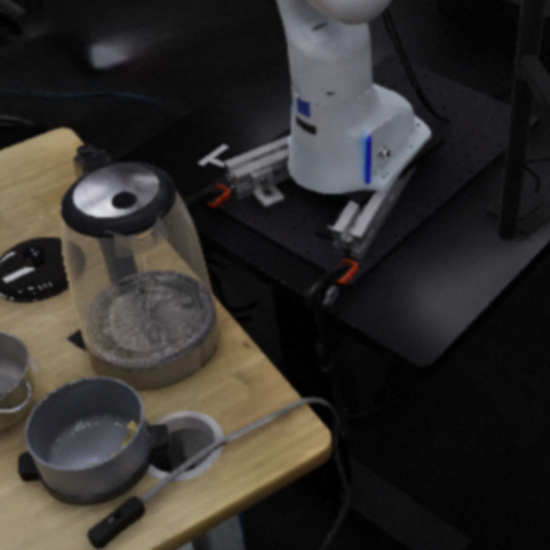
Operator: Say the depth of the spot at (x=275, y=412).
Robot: 1.20 metres
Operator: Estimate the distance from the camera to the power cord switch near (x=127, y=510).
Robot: 1.12 metres
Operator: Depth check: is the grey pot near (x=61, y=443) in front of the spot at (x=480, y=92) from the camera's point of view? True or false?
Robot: true
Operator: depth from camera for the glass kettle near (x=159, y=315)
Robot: 1.19 metres
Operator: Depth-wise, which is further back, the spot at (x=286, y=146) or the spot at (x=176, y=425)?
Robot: the spot at (x=286, y=146)
